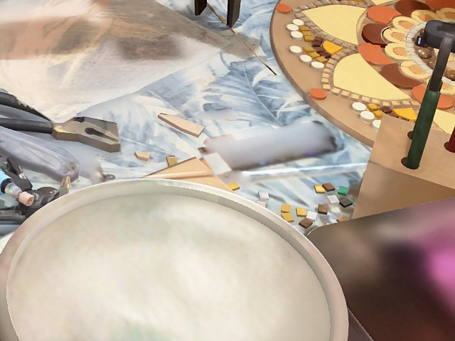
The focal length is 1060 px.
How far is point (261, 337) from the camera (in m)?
0.673
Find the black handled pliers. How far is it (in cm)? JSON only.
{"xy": [92, 133], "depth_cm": 103.8}
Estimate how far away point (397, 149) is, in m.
0.981
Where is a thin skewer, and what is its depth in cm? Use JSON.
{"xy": [222, 18], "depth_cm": 126.9}
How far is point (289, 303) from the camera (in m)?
0.700
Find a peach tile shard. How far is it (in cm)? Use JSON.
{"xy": [187, 128], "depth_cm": 107.7}
